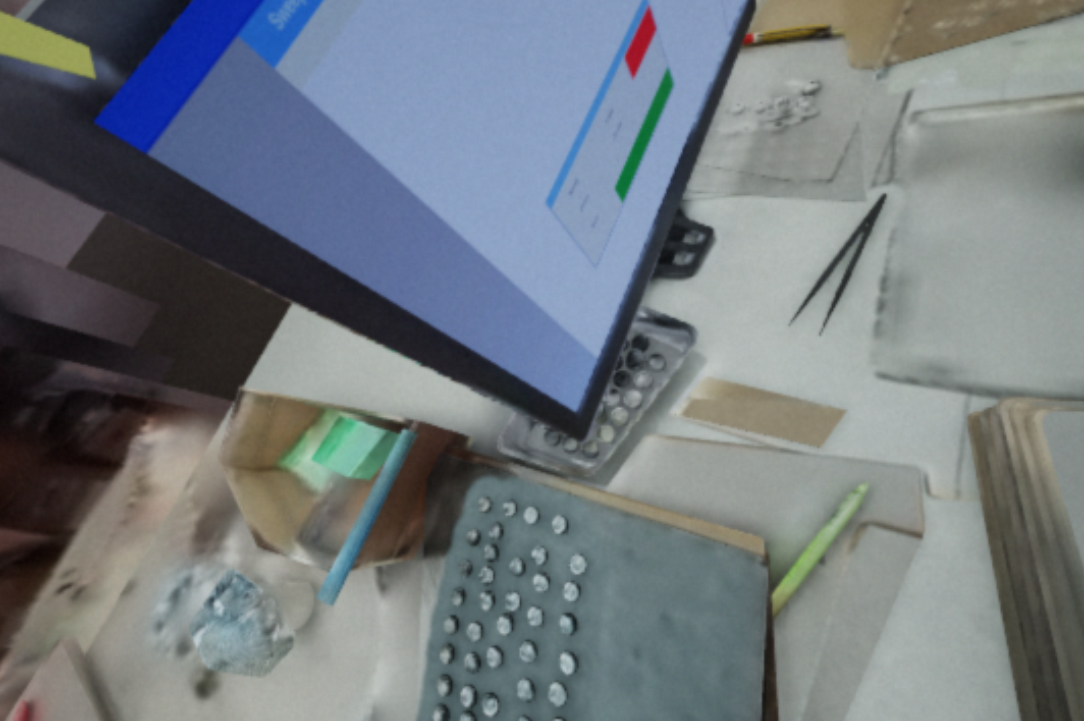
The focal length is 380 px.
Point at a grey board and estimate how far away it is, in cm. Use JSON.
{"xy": [661, 614], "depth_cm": 24.5}
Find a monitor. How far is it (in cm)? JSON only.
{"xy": [557, 125], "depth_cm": 19.8}
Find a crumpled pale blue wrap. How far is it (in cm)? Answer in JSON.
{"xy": [239, 644], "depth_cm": 33.6}
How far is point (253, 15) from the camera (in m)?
0.104
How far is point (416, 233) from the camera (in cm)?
15.1
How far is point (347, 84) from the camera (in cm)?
12.4
